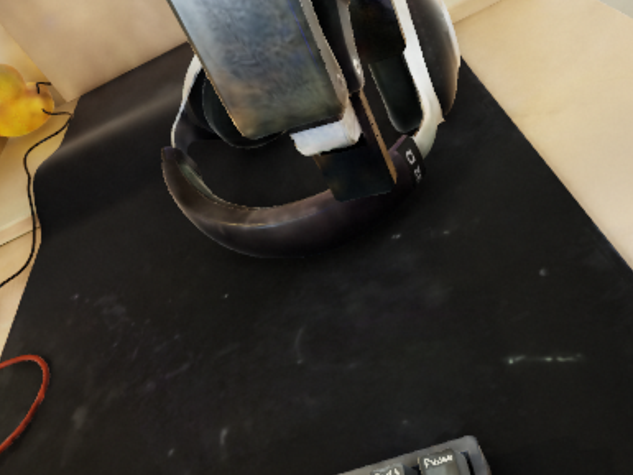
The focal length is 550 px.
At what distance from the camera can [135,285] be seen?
41.0 centimetres

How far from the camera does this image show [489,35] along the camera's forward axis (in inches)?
17.79

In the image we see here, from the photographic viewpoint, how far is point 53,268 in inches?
18.74

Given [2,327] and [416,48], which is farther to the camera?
[2,327]

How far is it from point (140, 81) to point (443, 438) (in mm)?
565

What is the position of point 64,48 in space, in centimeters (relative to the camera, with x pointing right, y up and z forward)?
(-29.4, 22.1, 67.3)

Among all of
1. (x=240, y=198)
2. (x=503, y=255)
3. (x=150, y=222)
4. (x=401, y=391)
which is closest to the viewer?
(x=401, y=391)

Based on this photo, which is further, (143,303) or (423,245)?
(143,303)

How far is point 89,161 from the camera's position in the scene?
535mm

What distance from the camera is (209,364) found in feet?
1.065

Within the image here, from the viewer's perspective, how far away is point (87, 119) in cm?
64.3

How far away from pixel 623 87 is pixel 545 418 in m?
0.233

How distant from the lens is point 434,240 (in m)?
0.316

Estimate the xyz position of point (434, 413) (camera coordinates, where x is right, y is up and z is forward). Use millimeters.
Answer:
(54, -80, 244)

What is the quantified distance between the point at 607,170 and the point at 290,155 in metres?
0.235

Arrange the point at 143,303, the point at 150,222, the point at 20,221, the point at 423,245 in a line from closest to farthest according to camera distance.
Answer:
the point at 423,245 → the point at 143,303 → the point at 150,222 → the point at 20,221

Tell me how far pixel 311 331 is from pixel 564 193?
162mm

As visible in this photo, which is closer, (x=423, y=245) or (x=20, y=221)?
(x=423, y=245)

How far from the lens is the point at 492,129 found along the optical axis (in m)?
0.363

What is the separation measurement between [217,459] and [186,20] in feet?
0.732

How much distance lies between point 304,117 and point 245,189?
310 mm

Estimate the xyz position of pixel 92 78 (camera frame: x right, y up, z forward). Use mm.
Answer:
(-273, 195, 699)

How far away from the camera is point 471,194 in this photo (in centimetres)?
33.0
